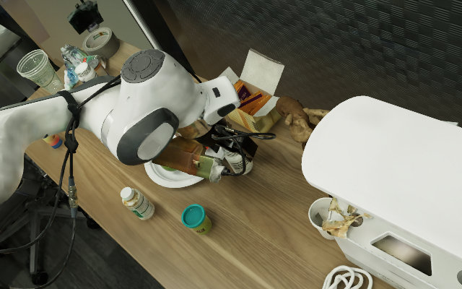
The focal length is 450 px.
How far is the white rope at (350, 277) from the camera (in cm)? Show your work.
Actual size ≈ 7.6 cm
Edge pixels: (326, 277), (371, 277)
Apparent size = 371 − 326 = 45 px
Distance from the camera = focal length × actual size / apparent size = 450 × 7.6 / 45 = 76.0 cm
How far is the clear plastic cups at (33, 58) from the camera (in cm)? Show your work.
Actual size ≈ 9.5 cm
Edge pixels: (19, 73), (42, 50)
Apparent size = √((42 − 19)² + (73 − 50)²) = 33 px
Distance from the camera = focal length × actual size / apparent size = 450 × 9.5 / 33 = 129.5 cm
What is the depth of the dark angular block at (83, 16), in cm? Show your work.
Actual size ≈ 10.6 cm
Edge pixels: (69, 22), (98, 11)
Apparent size = √((98 − 69)² + (22 − 11)²) = 31 px
Distance from the camera = focal length × actual size / apparent size = 450 × 10.6 / 31 = 153.9 cm
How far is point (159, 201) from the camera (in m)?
1.008
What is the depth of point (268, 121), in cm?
99.3
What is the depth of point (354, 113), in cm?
58.0
